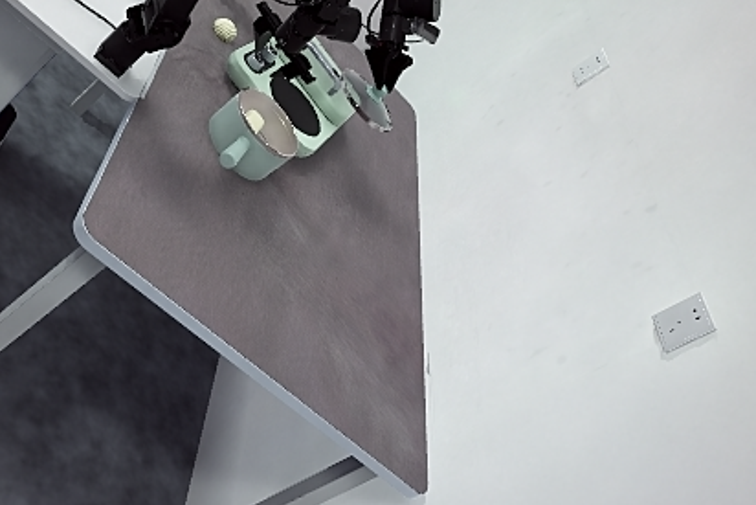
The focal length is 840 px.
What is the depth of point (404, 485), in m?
1.457
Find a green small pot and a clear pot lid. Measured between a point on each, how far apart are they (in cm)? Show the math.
Green small pot: at (230, 142), depth: about 153.1 cm
Clear pot lid: at (380, 118), depth: about 172.2 cm
Gap in the image plane: about 30.2 cm
Depth gap = 172.2 - 153.1 = 19.1 cm
Total distance = sqrt(gap in the image plane^2 + depth gap^2) = sqrt(30.2^2 + 19.1^2) = 35.7 cm
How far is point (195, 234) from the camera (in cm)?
136.5
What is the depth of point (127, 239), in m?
1.230
